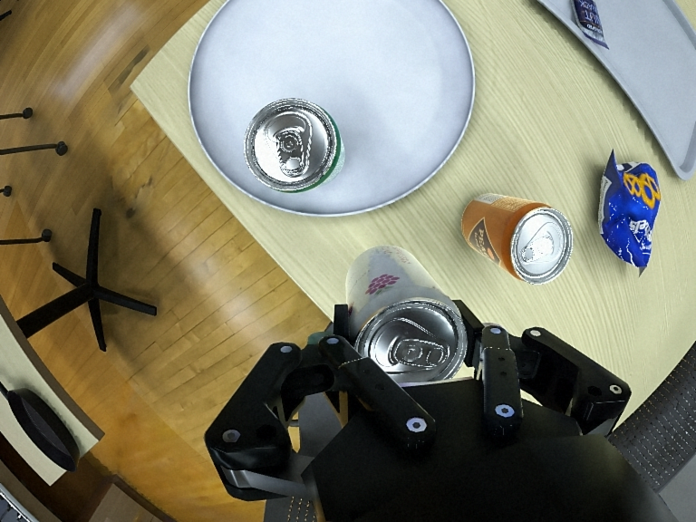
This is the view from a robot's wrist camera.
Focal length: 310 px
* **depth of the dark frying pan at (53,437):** 17.2 inches
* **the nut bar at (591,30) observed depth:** 7.7 inches
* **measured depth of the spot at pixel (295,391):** 4.5 inches
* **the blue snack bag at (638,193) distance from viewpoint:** 8.3 inches
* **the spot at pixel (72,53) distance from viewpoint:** 31.4 inches
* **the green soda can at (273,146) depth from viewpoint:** 6.5 inches
